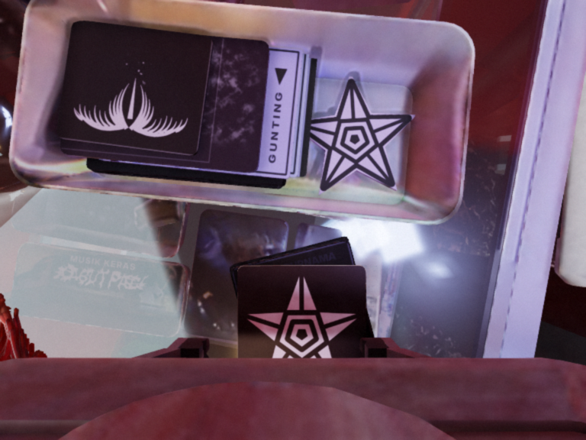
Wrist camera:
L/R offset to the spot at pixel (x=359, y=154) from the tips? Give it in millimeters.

40 mm right

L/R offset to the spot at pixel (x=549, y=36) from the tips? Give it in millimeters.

148 mm right

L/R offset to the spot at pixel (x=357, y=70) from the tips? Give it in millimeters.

38 mm right

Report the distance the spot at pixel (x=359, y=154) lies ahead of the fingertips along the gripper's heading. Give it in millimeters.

~11 mm

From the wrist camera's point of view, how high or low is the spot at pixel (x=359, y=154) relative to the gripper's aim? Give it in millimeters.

102 mm up

